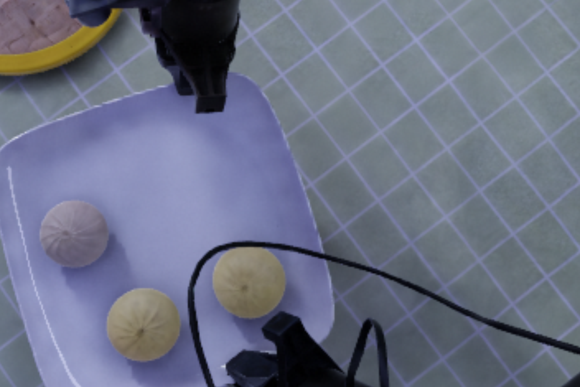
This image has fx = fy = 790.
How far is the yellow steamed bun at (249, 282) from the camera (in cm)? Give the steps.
True span ≈ 5.4 cm
Endpoints: (212, 282), (285, 282)
Span in the image = 285 - 212 = 73 px
Distance from the camera = focal length · true span / span in the image = 790 · 5.4 / 73 = 58.4 cm
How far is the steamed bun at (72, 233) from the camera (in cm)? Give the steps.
True span ≈ 5.1 cm
Endpoints: (39, 233), (108, 233)
Span in the image = 108 - 39 = 69 px
Distance from the camera = focal length · true span / span in the image = 790 · 5.1 / 69 = 58.4 cm
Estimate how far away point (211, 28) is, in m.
0.53
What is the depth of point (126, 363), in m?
0.61
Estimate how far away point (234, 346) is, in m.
0.61
